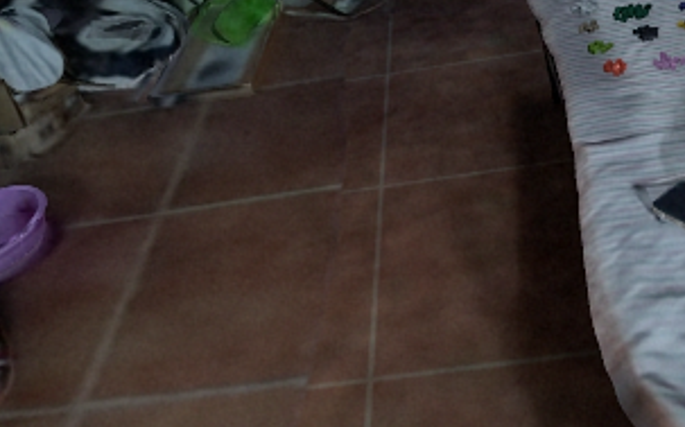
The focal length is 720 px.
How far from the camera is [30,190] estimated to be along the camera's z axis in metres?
2.048

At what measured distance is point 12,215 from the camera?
2.108 metres

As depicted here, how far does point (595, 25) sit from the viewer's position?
1.297 m

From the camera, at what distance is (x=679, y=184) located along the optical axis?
916mm
